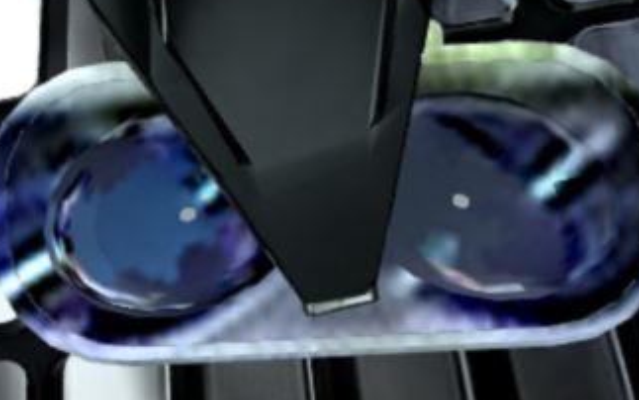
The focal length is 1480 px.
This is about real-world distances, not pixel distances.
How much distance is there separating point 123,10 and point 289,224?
0.02m

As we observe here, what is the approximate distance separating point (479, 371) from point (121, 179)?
0.648 feet

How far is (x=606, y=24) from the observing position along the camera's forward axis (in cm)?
36.9

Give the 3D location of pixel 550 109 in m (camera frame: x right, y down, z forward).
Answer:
(0.018, -0.007, 0.118)

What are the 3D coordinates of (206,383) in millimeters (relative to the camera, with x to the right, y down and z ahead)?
(-24, 39, 313)

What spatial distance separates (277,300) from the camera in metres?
0.12

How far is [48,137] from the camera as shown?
116mm

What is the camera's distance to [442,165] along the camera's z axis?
12.9 cm

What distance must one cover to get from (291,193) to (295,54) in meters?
0.01

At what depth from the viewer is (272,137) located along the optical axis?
0.11 m

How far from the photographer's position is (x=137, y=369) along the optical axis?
318 mm

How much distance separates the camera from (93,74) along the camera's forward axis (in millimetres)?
117

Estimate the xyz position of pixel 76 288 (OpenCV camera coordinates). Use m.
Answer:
(-0.019, 0.007, 0.117)

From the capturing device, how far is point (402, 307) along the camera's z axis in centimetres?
11.6

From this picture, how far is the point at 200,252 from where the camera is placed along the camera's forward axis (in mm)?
128
